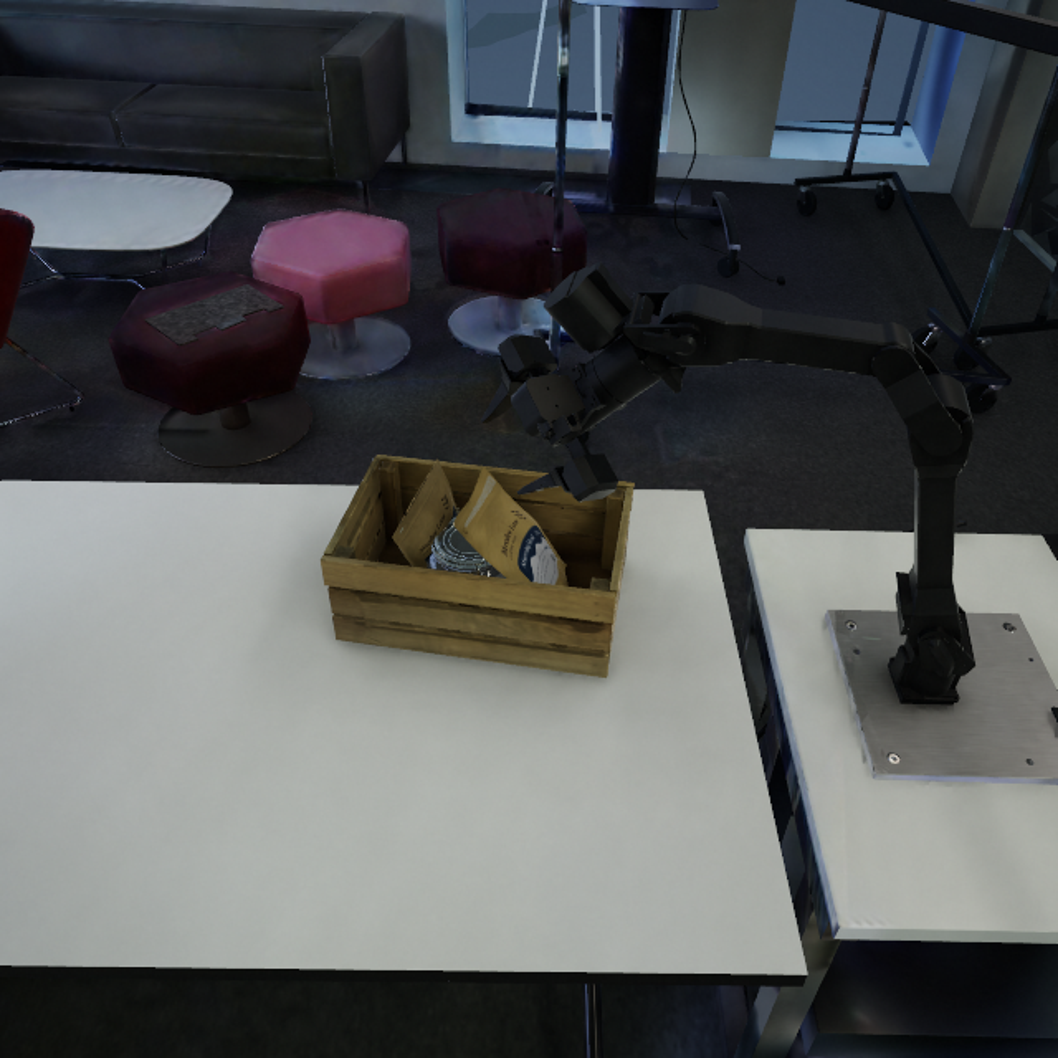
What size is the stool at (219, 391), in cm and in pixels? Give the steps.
True size ≈ 56.7 cm
Opposite edges: (197, 277), (235, 467)
Apparent size = √((235 − 197)² + (467 − 277)²) = 194 px
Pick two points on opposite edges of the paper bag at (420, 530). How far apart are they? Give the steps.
True size ≈ 11.6 cm
Opposite edges: (405, 558), (449, 482)
Apparent size = √((449 − 405)² + (558 − 482)²) = 88 px
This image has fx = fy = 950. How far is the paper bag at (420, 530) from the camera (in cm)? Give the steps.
Distance from the camera = focal length × true size / apparent size = 950 × 11.6 / 88 = 125.2 cm
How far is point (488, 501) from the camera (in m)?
1.214
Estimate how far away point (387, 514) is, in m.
1.319
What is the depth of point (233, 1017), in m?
1.562
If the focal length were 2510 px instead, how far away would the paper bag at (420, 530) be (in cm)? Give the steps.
Distance from the camera = focal length × true size / apparent size = 2510 × 11.6 / 88 = 330.9 cm
